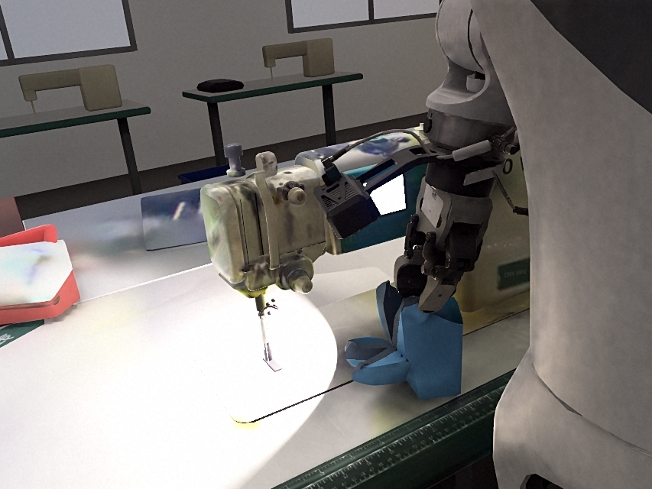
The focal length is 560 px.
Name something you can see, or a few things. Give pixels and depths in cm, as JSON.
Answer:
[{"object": "white sheet", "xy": [51, 263], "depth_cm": 83.5}]

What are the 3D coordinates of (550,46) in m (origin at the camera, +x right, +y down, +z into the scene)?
(0.079, -0.070, 0.201)

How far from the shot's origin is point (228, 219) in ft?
1.787

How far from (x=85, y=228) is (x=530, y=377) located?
108.6 cm

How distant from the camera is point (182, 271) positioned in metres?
0.929

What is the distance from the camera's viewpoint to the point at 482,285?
2.403 ft

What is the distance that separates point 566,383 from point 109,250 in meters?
0.951

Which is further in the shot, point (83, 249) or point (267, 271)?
point (83, 249)

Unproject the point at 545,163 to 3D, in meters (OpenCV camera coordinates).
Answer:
(0.087, -0.032, 0.227)

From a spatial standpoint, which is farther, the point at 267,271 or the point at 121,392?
the point at 121,392

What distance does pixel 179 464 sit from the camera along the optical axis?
20.39 inches

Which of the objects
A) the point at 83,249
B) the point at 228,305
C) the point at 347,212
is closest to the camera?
the point at 347,212

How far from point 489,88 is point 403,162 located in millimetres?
81

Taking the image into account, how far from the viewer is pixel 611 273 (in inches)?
8.22

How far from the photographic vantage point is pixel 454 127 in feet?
1.433

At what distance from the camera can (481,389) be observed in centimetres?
59.4

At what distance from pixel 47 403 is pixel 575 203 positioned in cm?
60.6

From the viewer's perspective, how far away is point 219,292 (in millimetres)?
847
